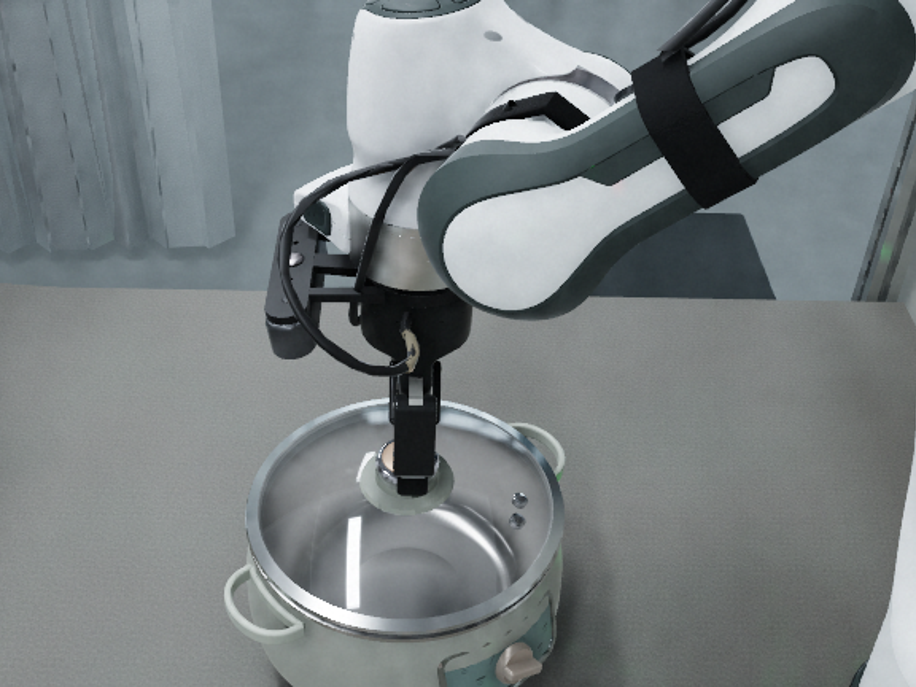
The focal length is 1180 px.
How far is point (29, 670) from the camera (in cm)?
94.9
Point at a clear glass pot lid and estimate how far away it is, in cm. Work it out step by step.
Pixel: (481, 516)
Edges: (244, 516), (564, 516)
Apparent size = 564 - 244 = 320 px
Physical size ≈ 24.4 cm
Depth = focal length * physical size / apparent size = 1180 * 24.4 / 320 = 90.0 cm
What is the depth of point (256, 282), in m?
2.60
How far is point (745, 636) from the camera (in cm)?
101.5
